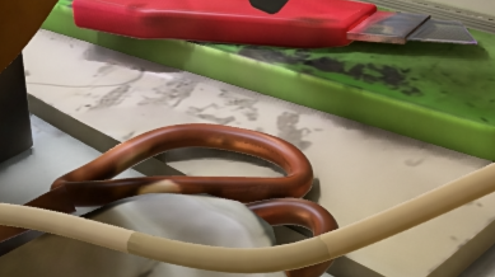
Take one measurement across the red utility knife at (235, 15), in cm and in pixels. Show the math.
True size ≈ 17.0 cm
Opposite edges: (72, 3), (470, 33)
Apparent size = √((470 - 72)² + (33 - 3)²) = 399 px
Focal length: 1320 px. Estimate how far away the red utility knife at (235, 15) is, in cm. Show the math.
Depth = focal length × true size / apparent size = 1320 × 17.0 / 399 = 56.2 cm
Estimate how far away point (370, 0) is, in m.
0.589
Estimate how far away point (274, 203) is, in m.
0.471
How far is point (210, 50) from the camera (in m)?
0.561
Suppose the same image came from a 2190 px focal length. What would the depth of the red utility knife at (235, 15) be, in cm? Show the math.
Depth = focal length × true size / apparent size = 2190 × 17.0 / 399 = 93.3 cm
